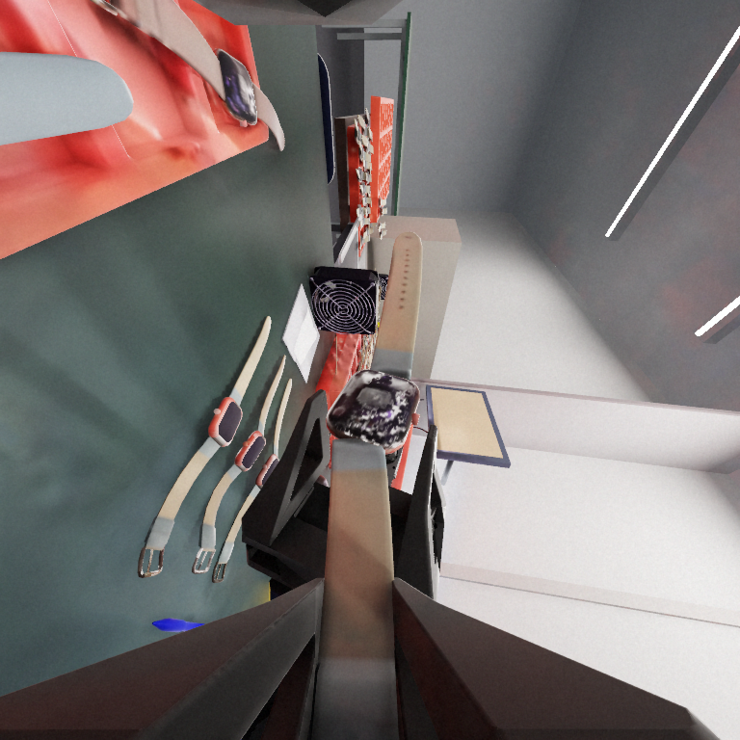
estimated depth of the pink watch at (209, 64): 17.2 centimetres
camera range to the cream watch at (356, 660): 7.0 centimetres
lens-to-white paper sheet at (294, 318) distance: 43.4 centimetres
the point at (106, 42) z distance from camera: 13.0 centimetres
farther target (the point at (381, 512), the point at (201, 718)): The point at (381, 512)
the point at (403, 272) depth estimate: 17.4 centimetres
the point at (24, 181) camera depth: 10.4 centimetres
